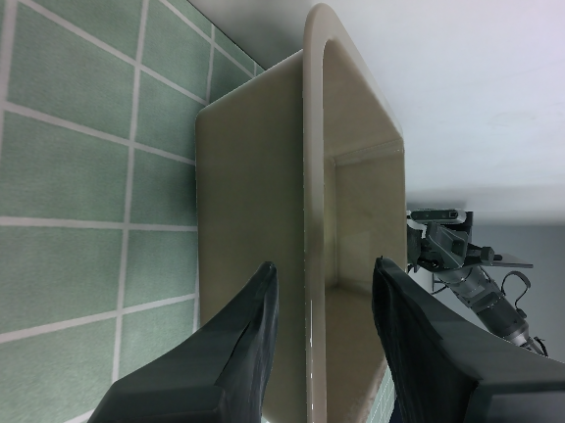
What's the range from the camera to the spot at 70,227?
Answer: about 13.5 centimetres
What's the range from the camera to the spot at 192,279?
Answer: about 19.1 centimetres
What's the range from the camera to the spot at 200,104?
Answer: about 19.9 centimetres
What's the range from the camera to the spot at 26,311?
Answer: about 12.3 centimetres
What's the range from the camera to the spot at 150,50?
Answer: about 16.7 centimetres
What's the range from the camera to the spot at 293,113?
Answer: about 14.1 centimetres
